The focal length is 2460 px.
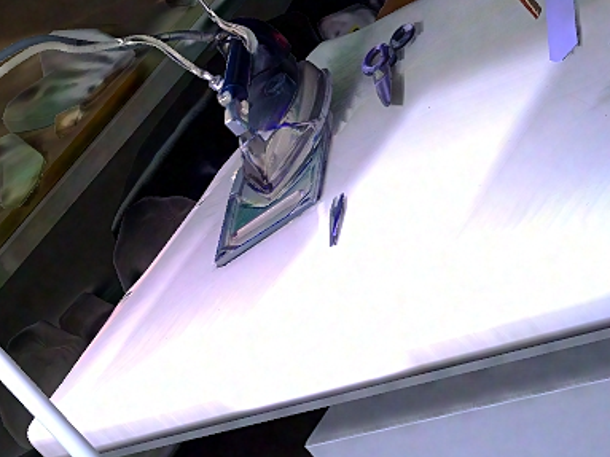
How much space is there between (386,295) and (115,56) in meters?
1.34

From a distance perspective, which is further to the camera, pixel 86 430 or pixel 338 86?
pixel 338 86

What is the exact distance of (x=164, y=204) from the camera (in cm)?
384.7

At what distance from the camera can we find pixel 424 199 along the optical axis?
265.4 cm

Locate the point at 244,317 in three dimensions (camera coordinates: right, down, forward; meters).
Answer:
(-0.067, 0.099, 2.741)

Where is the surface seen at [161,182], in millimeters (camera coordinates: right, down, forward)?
(-234, -75, 4009)

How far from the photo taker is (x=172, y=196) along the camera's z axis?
3888 millimetres

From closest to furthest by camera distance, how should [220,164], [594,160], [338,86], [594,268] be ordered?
[594,268] → [594,160] → [338,86] → [220,164]

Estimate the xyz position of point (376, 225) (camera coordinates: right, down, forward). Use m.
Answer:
(0.078, -0.003, 2.690)

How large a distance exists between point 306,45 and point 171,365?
143.7cm

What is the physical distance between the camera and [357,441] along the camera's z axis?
2.75 metres

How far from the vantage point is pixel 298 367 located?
8.399 feet

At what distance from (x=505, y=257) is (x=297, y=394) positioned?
12.71 inches

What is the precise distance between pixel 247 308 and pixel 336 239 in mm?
128

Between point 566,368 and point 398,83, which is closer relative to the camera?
point 566,368

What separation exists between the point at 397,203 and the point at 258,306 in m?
0.20

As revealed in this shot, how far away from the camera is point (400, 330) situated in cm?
243.8

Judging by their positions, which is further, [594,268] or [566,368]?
[566,368]

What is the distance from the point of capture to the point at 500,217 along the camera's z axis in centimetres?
247.4

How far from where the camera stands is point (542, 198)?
8.011 ft

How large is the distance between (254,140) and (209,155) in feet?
3.08

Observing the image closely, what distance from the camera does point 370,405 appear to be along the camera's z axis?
277.6 cm

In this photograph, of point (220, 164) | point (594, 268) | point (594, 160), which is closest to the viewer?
point (594, 268)
